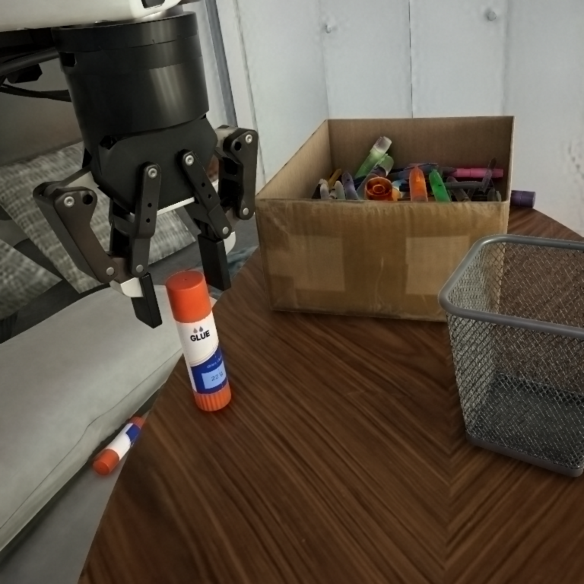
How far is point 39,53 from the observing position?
279 millimetres

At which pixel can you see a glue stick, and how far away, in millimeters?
[213,373], 421 millimeters

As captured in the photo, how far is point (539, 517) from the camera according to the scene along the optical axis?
1.084 ft

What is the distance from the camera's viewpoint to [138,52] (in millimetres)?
289

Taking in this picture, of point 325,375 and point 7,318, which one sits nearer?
point 325,375

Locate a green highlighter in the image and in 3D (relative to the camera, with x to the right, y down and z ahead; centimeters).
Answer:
(439, 195), at (13.3, -8.8, 53.8)

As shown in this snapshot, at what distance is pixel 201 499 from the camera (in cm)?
36.9

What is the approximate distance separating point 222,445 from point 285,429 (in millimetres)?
45

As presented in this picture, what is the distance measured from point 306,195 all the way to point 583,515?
0.390 m

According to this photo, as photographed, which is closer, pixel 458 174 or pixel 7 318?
pixel 458 174

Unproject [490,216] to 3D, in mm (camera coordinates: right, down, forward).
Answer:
(145, -56, 437)

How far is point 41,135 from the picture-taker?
1849mm

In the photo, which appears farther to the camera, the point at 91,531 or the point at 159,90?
the point at 91,531

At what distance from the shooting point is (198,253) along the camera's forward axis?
179.0 centimetres

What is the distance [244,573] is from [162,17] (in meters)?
0.292

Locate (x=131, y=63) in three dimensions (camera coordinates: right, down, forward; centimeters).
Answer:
(-7.8, -11.1, 29.0)

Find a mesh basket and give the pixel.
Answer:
(514, 408)

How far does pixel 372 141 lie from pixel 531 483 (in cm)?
42.8

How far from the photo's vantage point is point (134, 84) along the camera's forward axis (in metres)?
0.295

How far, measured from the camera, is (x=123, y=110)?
0.987 ft
